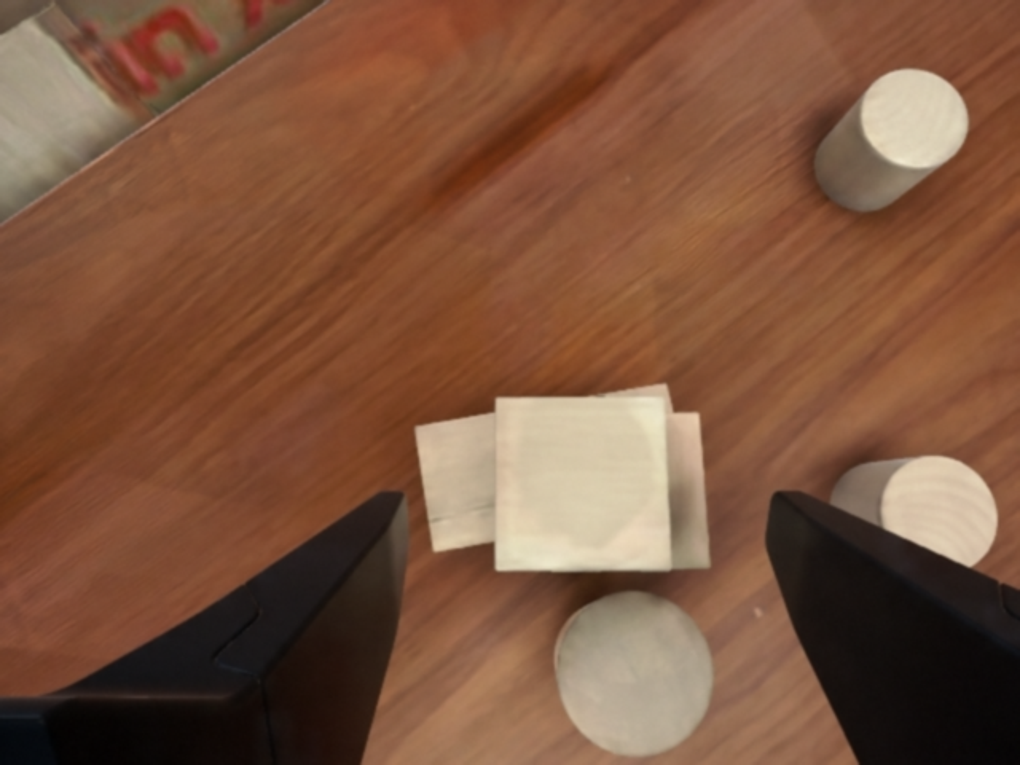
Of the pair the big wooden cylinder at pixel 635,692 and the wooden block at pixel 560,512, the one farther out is the big wooden cylinder.
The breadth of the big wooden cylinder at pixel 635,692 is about 3.1 centimeters.
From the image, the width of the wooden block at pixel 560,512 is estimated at 2.9 centimeters.
